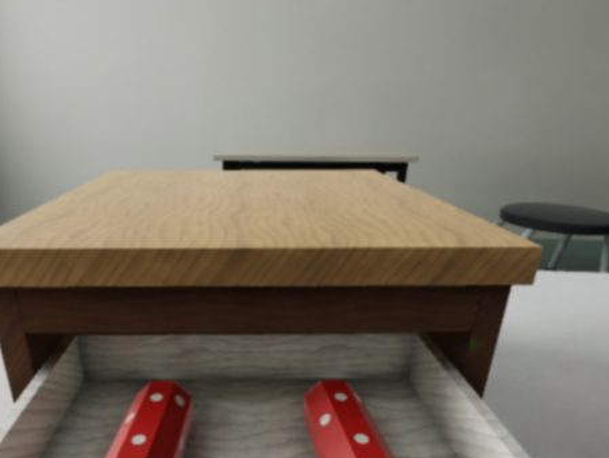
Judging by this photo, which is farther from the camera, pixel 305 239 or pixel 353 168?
pixel 353 168

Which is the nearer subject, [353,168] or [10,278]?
[10,278]

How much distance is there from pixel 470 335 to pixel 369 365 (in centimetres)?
5.1

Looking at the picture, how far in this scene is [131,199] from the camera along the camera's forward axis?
0.219m

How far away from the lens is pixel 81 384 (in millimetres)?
182

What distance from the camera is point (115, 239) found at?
0.149 m

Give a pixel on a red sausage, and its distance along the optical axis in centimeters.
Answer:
(362, 454), 12.8 centimeters

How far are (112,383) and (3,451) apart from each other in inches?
2.77

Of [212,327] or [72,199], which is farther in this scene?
[72,199]

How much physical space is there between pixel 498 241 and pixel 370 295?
0.048m

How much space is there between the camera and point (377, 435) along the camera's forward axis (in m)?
0.141

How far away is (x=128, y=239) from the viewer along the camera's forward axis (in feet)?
0.490

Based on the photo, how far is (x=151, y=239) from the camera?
0.151m

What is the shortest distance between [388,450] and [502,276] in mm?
72

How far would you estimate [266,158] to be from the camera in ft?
6.005

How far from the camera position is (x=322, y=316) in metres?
0.162

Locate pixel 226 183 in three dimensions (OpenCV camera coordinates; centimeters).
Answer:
(-5.2, -2.8, 27.6)

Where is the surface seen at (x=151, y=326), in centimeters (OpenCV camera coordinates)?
(-5.8, 3.6, 15.3)
